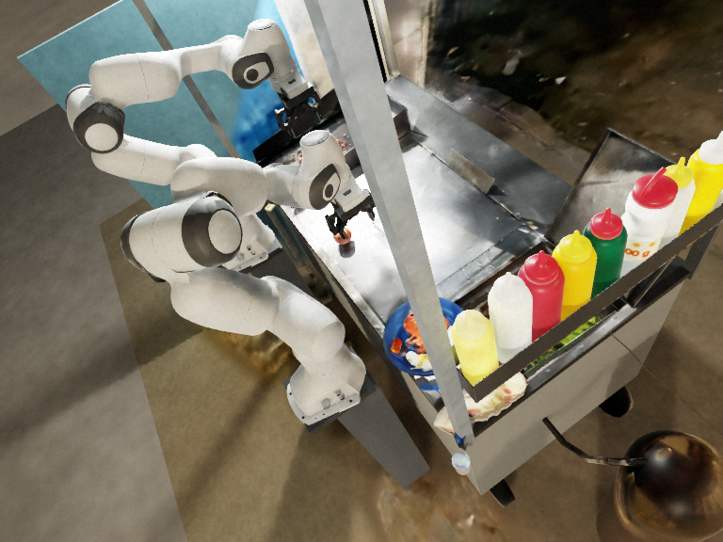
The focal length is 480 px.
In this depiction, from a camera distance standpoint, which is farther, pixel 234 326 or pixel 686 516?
pixel 686 516

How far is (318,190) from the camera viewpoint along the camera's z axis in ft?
3.467

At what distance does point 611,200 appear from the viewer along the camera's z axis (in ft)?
3.965

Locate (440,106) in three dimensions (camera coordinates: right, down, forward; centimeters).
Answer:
(30.4, -63.6, 184.9)

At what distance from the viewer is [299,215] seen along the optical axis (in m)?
1.713

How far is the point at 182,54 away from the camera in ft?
3.998

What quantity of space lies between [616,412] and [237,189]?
1.759 m

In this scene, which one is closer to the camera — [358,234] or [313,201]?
[313,201]

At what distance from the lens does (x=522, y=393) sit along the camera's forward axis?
113.8 centimetres

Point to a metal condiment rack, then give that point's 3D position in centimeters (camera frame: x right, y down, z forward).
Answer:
(536, 349), at (29.8, 13.4, 81.4)

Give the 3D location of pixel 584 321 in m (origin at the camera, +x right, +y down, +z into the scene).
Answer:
(0.398, 0.090, 0.853)

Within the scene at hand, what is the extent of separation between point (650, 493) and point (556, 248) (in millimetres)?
719

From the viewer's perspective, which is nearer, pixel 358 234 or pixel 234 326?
pixel 234 326

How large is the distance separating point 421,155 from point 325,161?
72.5 centimetres

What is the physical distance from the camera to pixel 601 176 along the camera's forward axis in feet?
4.004

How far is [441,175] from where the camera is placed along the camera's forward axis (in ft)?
5.365

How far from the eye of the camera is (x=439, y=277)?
140.4cm

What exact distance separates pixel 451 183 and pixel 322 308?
821 millimetres
